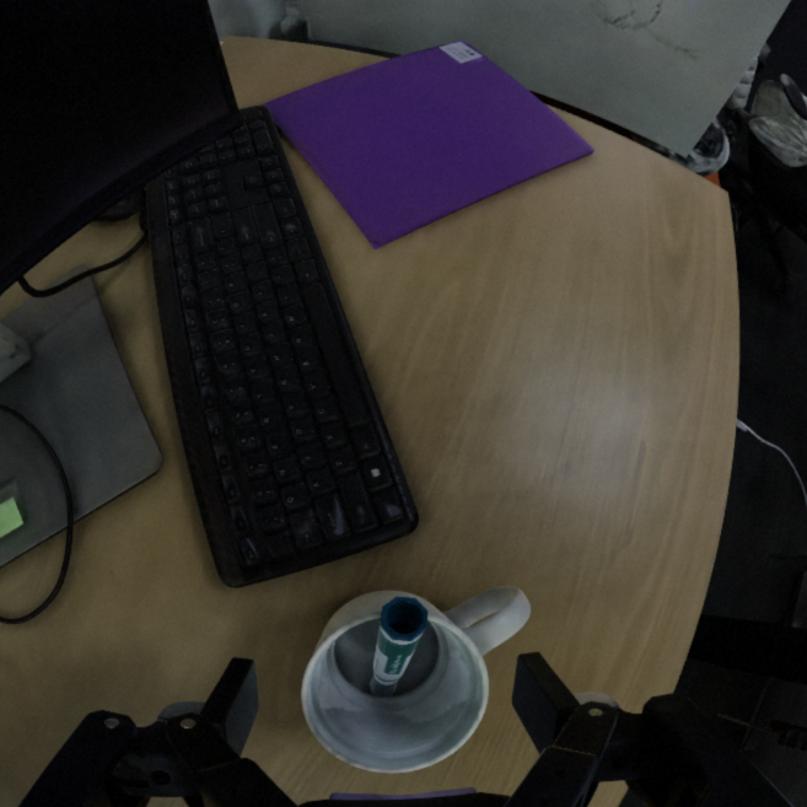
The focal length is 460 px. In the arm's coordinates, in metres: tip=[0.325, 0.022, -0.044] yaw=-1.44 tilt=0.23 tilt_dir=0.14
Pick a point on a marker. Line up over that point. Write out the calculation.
Marker: at (401, 624)
Going straight down, the gripper lands at: (380, 642)
Offset right in the picture ≈ 0.009 m
Offset up in the picture ≈ 0.007 m
Picture right, in the arm's axes = (cos(yaw), sin(yaw)) = (cos(-1.44), sin(-1.44)) = (0.130, -0.991)
Picture up, in the arm's axes = (-sin(yaw), cos(yaw)) = (0.991, 0.130)
Move = offset right × picture right + offset up × picture up = 0.009 × (0.130, -0.991) + 0.007 × (0.991, 0.130) = (0.008, -0.008) m
Target = tip + move = (0.325, 0.022) + (0.008, -0.008) = (0.333, 0.014) m
Length of the move = √(0.008² + (-0.008)²) = 0.011 m
Already lined up (within 0.02 m)? 0.011 < 0.02, so yes
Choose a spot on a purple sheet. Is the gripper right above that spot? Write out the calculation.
Purple sheet: at (389, 155)
Going straight down, the gripper lands at: (380, 642)
Offset right in the picture ≈ 0.018 m
Offset up in the picture ≈ 0.393 m
Picture right, in the arm's axes = (cos(yaw), sin(yaw)) = (cos(-1.44), sin(-1.44)) = (0.130, -0.991)
Picture up, in the arm's axes = (-sin(yaw), cos(yaw)) = (0.991, 0.130)
Move = offset right × picture right + offset up × picture up = 0.018 × (0.130, -0.991) + 0.393 × (0.991, 0.130) = (0.392, 0.033) m
Target = tip + move = (0.325, 0.022) + (0.392, 0.033) = (0.717, 0.055) m
Length of the move = √(0.392² + 0.033²) = 0.393 m
Lined up (within 0.02 m)? 0.393 ≥ 0.02, so no
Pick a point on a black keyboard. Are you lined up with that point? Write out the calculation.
Black keyboard: at (235, 362)
Going straight down, the gripper lands at: (380, 642)
Offset right in the picture ≈ -0.100 m
Offset up in the picture ≈ 0.166 m
Picture right, in the arm's axes = (cos(yaw), sin(yaw)) = (cos(-1.44), sin(-1.44)) = (0.130, -0.991)
Picture up, in the arm's axes = (-sin(yaw), cos(yaw)) = (0.991, 0.130)
Move = offset right × picture right + offset up × picture up = -0.100 × (0.130, -0.991) + 0.166 × (0.991, 0.130) = (0.152, 0.121) m
Target = tip + move = (0.325, 0.022) + (0.152, 0.121) = (0.477, 0.143) m
Length of the move = √(0.152² + 0.121²) = 0.194 m
Lined up (within 0.02 m)? 0.194 ≥ 0.02, so no
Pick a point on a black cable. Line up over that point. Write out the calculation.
Black cable: at (59, 584)
Going straight down, the gripper lands at: (380, 642)
Offset right in the picture ≈ -0.240 m
Offset up in the picture ≈ -0.010 m, ignoring height (the point only appears above the landing spot because of the viewpoint)
Picture right, in the arm's axes = (cos(yaw), sin(yaw)) = (cos(-1.44), sin(-1.44)) = (0.130, -0.991)
Picture up, in the arm's axes = (-sin(yaw), cos(yaw)) = (0.991, 0.130)
Move = offset right × picture right + offset up × picture up = -0.240 × (0.130, -0.991) + (-0.010) × (0.991, 0.130) = (-0.041, 0.237) m
Target = tip + move = (0.325, 0.022) + (-0.041, 0.237) = (0.284, 0.259) m
Length of the move = √((-0.041)² + 0.237²) = 0.241 m
Already lined up (within 0.02 m)? 0.241 ≥ 0.02, so no
